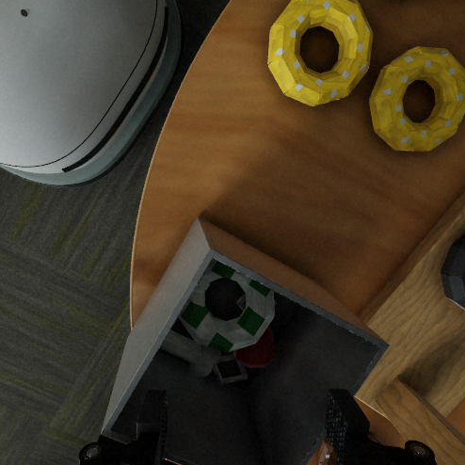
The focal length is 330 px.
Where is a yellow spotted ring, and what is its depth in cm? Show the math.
Position in the image: (329, 84)
Edges: (279, 16), (361, 78)
Span in the image = √((361 - 279)² + (78 - 16)²) = 103 px
True span ≈ 5.3 cm
Depth = focal length × true span / span in the image = 330 × 5.3 / 103 = 17.0 cm
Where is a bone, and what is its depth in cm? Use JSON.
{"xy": [198, 357], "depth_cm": 19.4}
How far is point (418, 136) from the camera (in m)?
0.182
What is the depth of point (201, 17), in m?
0.867
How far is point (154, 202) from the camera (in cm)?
19.0
